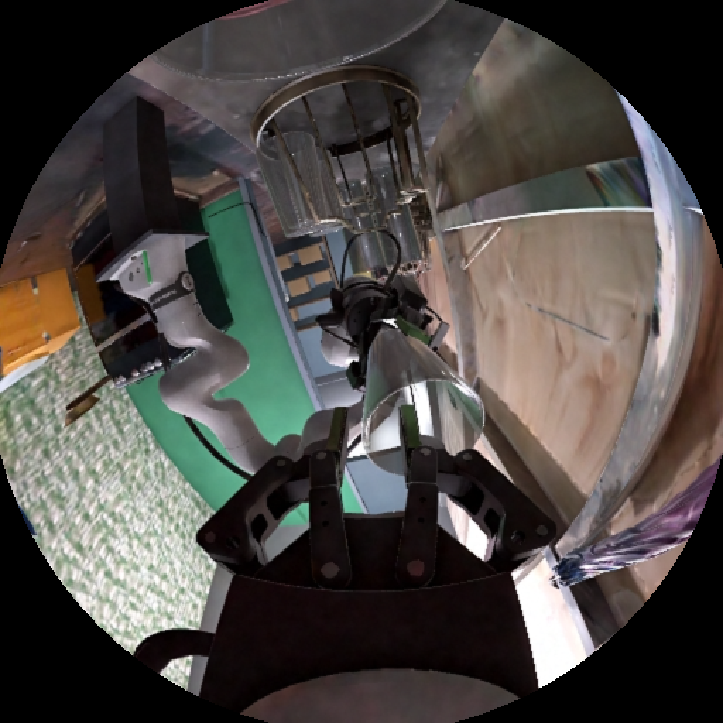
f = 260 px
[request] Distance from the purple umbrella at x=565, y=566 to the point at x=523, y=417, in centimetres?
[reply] 38.2 centimetres
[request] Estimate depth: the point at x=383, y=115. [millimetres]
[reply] The camera is 232 millimetres from the point at x=383, y=115.
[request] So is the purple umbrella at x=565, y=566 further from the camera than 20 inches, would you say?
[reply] No
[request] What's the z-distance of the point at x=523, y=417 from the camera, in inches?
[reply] 21.1 inches.
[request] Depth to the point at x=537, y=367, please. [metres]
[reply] The point at x=537, y=367 sits about 0.443 metres away.
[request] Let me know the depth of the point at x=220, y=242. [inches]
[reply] I'd estimate 50.1 inches.
